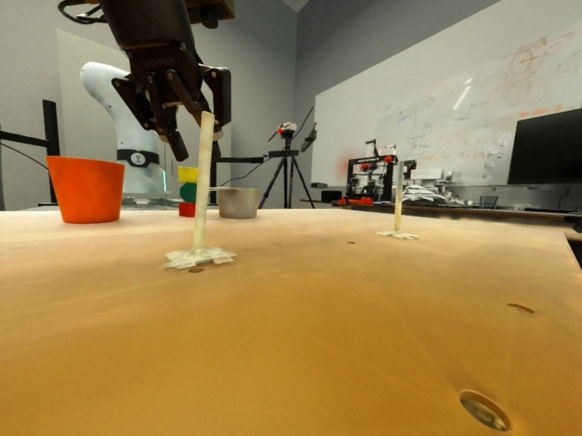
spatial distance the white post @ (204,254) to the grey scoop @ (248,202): 244 millimeters
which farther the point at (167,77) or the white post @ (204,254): the point at (167,77)
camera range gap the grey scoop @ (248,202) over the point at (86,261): 249 millimeters
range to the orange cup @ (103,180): 264 millimeters
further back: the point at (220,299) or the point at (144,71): the point at (144,71)
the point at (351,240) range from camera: 236 millimeters
